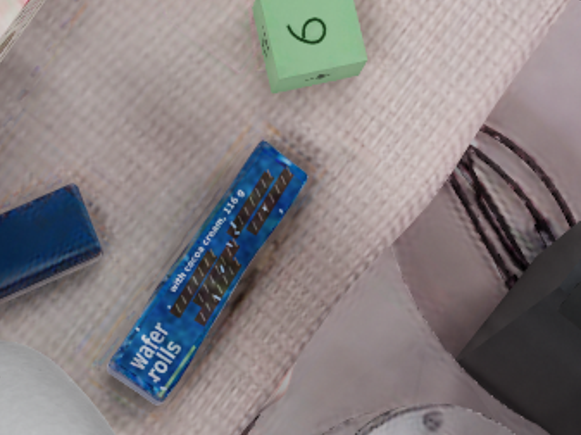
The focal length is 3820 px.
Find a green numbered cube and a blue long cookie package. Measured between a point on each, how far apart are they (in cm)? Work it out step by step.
Green numbered cube: pixel (295, 49), depth ≈ 287.8 cm
Blue long cookie package: pixel (202, 294), depth ≈ 287.1 cm
Offset across the image ≈ 19.7 cm
Depth offset = 287.8 - 287.1 = 0.7 cm
Total distance = sqrt(offset across the image^2 + depth offset^2) = sqrt(19.7^2 + 0.7^2) = 19.7 cm
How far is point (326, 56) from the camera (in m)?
2.878
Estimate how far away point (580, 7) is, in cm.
369.1
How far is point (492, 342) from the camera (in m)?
3.322
